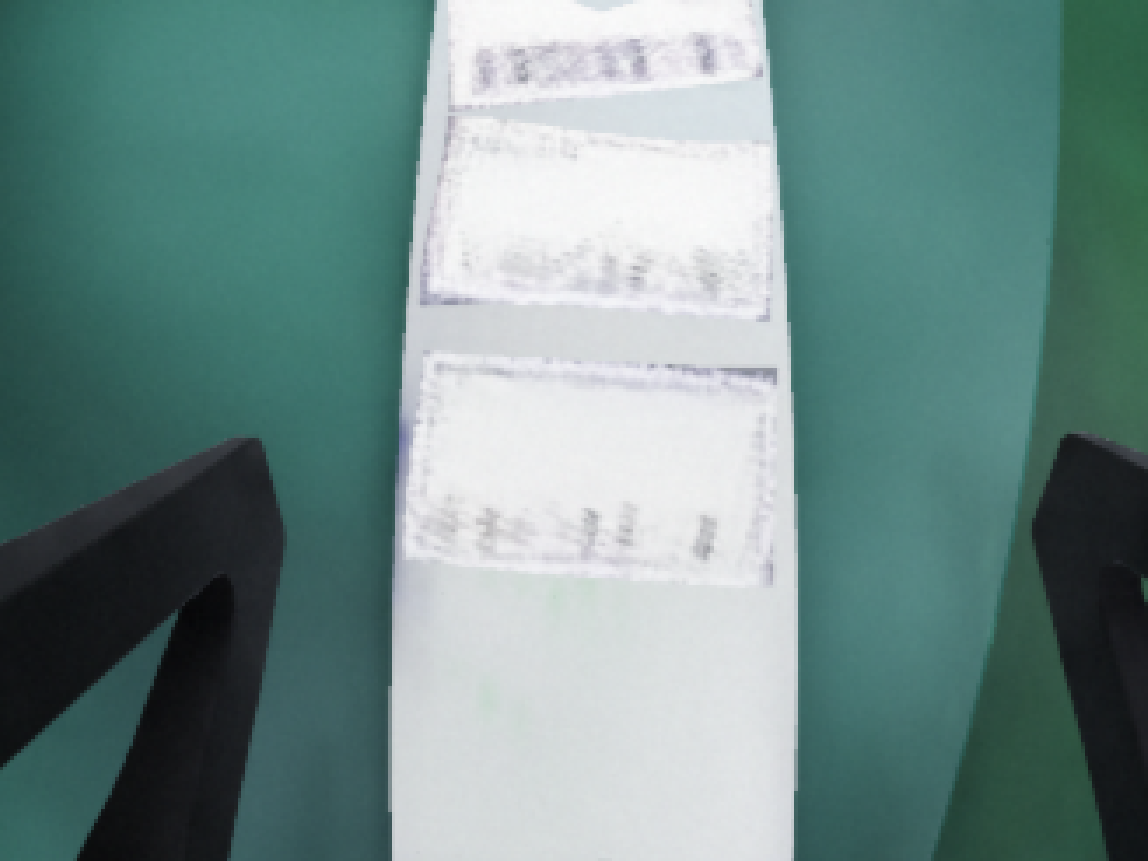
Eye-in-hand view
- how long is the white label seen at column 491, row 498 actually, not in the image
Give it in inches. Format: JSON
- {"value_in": 2}
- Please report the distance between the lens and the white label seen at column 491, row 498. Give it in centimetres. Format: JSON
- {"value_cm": 13}
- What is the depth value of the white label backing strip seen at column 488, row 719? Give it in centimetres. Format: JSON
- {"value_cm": 13}
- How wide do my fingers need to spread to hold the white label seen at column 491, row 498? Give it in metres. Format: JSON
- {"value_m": 0.03}
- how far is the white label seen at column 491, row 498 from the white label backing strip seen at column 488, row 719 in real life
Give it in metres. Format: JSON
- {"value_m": 0.03}
